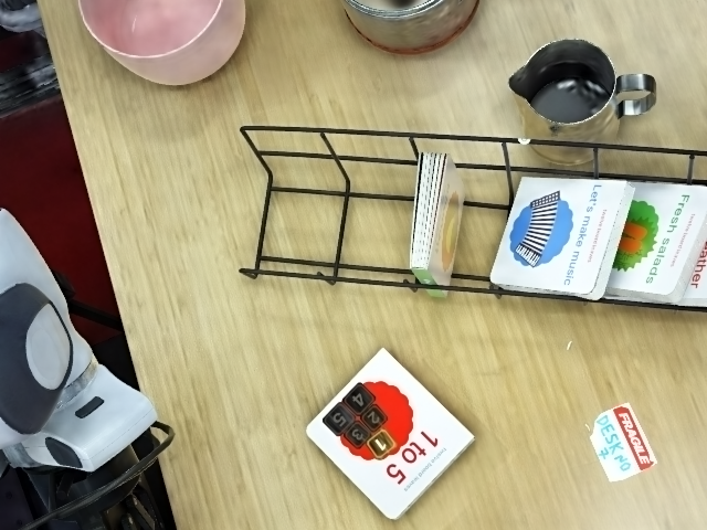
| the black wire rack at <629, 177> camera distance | 99.6 cm |
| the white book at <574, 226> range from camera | 99.4 cm |
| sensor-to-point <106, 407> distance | 91.1 cm |
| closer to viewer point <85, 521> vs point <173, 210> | point <85, 521> |
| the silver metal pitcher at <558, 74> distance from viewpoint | 106.5 cm |
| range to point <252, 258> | 109.6 cm |
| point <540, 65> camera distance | 102.9 cm |
